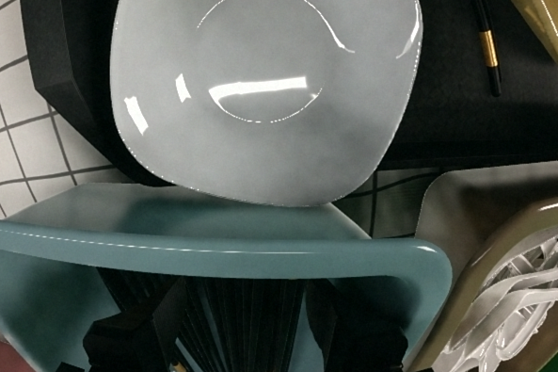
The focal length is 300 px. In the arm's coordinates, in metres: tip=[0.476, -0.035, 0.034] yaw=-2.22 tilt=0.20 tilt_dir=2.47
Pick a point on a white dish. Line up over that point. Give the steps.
White dish: at (256, 77)
Spot straight below the gripper: (248, 275)
Offset right in the picture ≈ 0.004 m
Offset up in the picture ≈ 0.107 m
Picture right, in the arm's axes = (cos(yaw), sin(yaw)) = (cos(-2.22), sin(-2.22)) = (-0.605, -0.797)
Picture up, in the arm's axes = (-sin(yaw), cos(yaw)) = (0.797, -0.605)
Move = offset right * picture right + offset up * picture up = 0.004 * (-0.605, -0.797) + 0.107 * (0.797, -0.605) = (0.083, -0.068) m
Goal = tip + move = (0.476, -0.035) + (0.083, -0.068) = (0.559, -0.103) m
Distance to move = sqrt(0.083^2 + (-0.068)^2) = 0.107 m
Lined up already (within 0.02 m)? 0.107 >= 0.02, so no
